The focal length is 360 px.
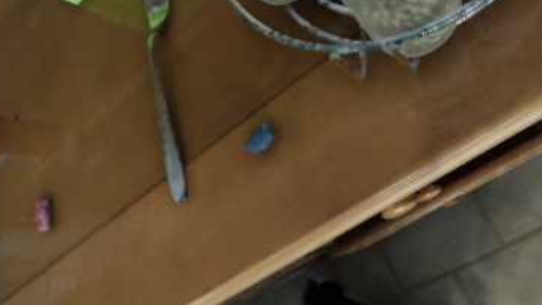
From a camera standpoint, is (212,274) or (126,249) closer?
(212,274)

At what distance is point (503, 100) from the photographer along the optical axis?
150 millimetres

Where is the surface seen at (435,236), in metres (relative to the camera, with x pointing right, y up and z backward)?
(0.471, -0.240, -0.953)

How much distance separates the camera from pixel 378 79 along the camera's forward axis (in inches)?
7.30

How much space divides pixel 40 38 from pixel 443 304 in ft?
3.341

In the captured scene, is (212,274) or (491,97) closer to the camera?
(491,97)

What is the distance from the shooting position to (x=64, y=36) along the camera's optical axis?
339 millimetres

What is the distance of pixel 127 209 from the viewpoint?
0.923 ft

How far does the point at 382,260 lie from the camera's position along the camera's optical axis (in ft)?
3.389

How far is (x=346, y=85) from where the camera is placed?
7.70 inches

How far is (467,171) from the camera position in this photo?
2.604ft

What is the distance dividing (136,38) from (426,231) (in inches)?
36.22

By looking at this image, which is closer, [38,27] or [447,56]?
[447,56]

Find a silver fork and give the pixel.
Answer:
[178, 183]

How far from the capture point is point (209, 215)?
241mm

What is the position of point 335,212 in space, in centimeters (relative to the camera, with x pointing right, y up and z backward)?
(3.7, -3.2, -19.2)

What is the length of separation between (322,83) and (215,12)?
9.4cm

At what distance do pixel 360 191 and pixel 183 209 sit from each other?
122 millimetres
